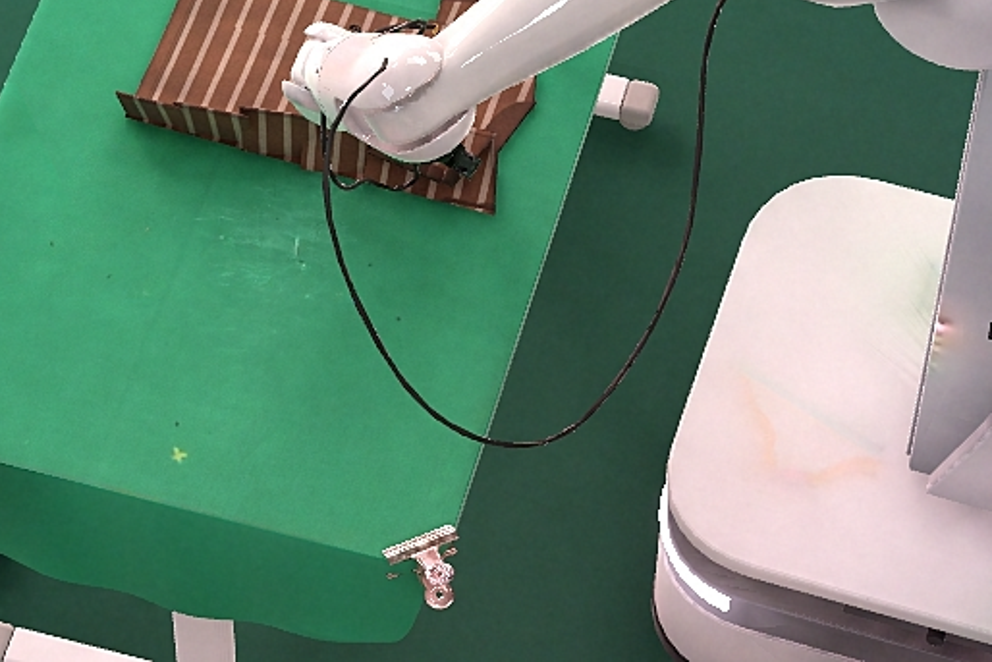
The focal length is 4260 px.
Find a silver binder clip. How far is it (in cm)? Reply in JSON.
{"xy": [419, 551], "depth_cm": 412.6}
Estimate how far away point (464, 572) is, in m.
4.894
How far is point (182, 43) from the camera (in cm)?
447.7
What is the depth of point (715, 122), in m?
5.253
